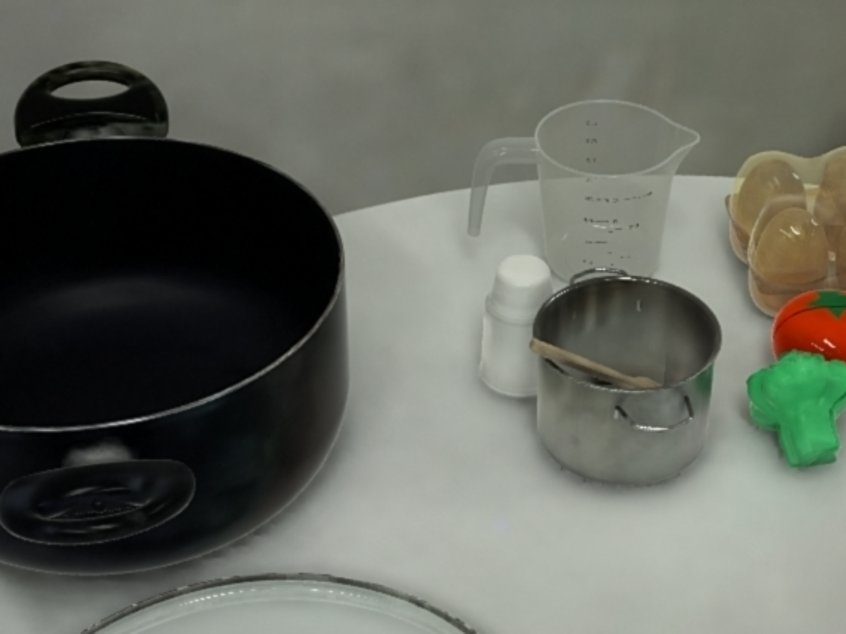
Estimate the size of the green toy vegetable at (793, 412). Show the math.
True size ≈ 5.2 cm
Edges: (783, 448), (811, 353)
Size in pixels = √((811 − 783)² + (448 − 353)²) = 99 px
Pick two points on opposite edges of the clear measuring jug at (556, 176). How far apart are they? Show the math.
True size ≈ 11.2 cm
Edges: (480, 151), (666, 213)
Size in pixels = √((666 − 480)² + (213 − 151)²) = 196 px
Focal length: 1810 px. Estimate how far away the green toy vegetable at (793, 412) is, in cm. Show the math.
Depth = focal length × true size ÷ size in pixels = 1810 × 5.2 ÷ 99 = 95.1 cm
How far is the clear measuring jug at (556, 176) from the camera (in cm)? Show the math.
Depth = focal length × true size ÷ size in pixels = 1810 × 11.2 ÷ 196 = 103.4 cm
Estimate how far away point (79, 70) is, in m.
1.006
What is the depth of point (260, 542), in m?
0.889
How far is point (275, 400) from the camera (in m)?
0.835
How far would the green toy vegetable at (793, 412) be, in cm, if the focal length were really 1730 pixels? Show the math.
Depth = focal length × true size ÷ size in pixels = 1730 × 5.2 ÷ 99 = 90.9 cm
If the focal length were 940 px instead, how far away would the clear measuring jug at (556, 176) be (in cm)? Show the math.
Depth = focal length × true size ÷ size in pixels = 940 × 11.2 ÷ 196 = 53.7 cm
